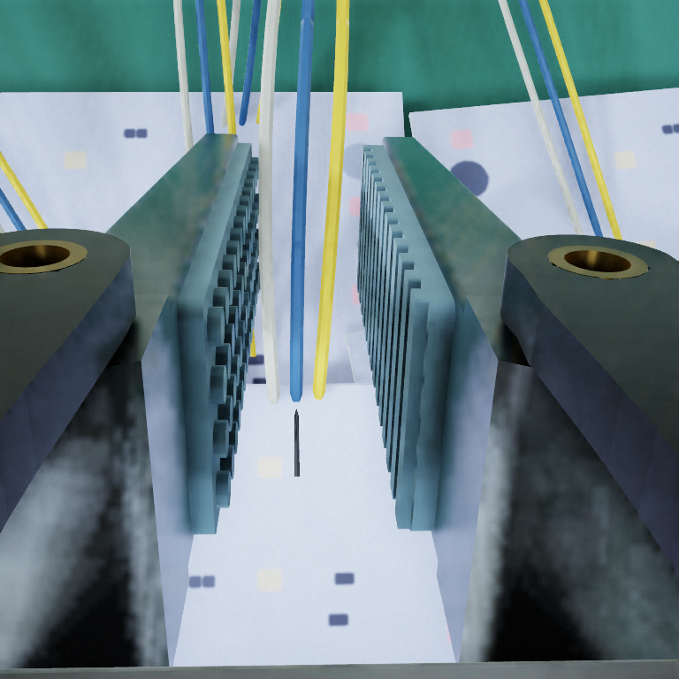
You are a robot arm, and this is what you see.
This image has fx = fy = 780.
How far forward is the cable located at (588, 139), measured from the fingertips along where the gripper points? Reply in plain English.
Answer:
Around 20 millimeters to go.
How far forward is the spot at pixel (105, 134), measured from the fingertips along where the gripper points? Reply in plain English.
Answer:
Around 27 millimeters to go.
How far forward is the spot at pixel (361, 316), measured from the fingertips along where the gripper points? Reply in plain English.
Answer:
Around 8 millimeters to go.
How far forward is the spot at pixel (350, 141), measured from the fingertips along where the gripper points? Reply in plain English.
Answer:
Around 26 millimeters to go.
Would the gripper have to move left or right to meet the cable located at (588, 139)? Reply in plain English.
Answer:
Going by the photo, right.
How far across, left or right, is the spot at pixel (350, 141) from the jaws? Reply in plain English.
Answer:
I'd say 7 millimeters right.
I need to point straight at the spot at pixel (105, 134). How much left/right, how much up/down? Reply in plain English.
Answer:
35 millimeters left and 8 millimeters up.
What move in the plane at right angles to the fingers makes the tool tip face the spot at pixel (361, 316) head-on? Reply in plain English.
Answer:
8 millimeters right and 19 millimeters down in the tool frame.
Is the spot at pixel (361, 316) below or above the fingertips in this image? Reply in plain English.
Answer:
The spot at pixel (361, 316) appears below the fingertips in the image.
